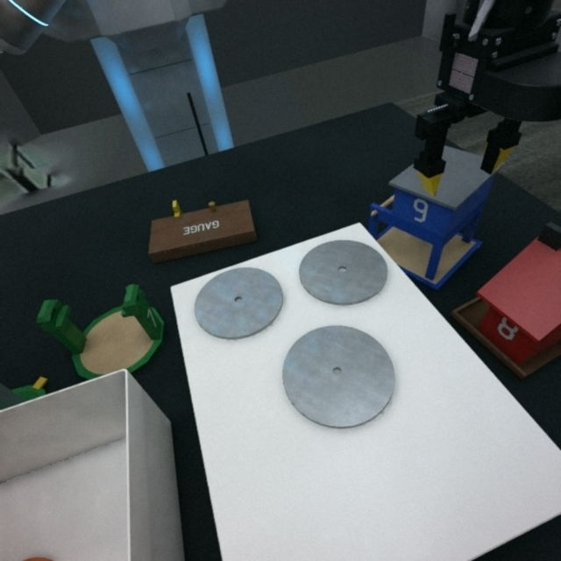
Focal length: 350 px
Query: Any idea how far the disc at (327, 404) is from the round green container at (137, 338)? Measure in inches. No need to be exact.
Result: around 15 inches
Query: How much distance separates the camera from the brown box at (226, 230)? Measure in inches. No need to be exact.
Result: around 28 inches
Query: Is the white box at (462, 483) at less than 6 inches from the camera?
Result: no
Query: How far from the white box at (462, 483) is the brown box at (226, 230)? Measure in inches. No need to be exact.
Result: around 22 inches
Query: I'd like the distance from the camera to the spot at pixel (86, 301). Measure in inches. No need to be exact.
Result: around 27 inches
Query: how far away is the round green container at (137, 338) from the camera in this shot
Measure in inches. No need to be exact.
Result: around 23 inches
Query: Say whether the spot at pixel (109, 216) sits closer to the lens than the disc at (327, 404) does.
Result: no
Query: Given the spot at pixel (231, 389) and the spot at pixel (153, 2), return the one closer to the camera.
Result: the spot at pixel (231, 389)
